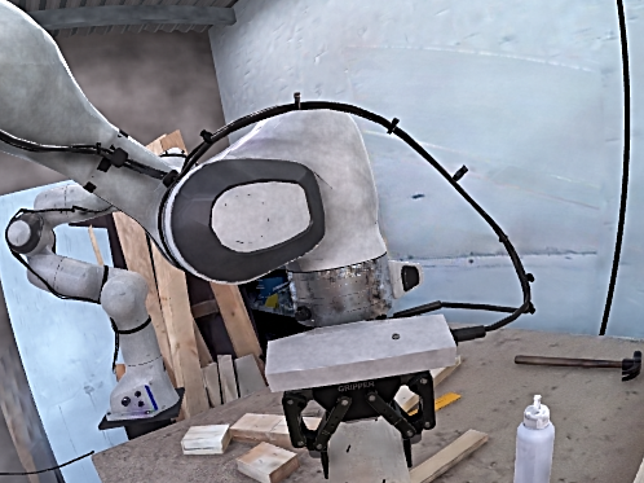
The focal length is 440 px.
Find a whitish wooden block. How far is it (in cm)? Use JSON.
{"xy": [195, 438], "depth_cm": 92.1}
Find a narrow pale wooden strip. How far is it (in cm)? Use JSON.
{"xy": [422, 470], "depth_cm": 67.2}
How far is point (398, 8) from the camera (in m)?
1.280
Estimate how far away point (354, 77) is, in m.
1.554
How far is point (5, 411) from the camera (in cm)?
169.0
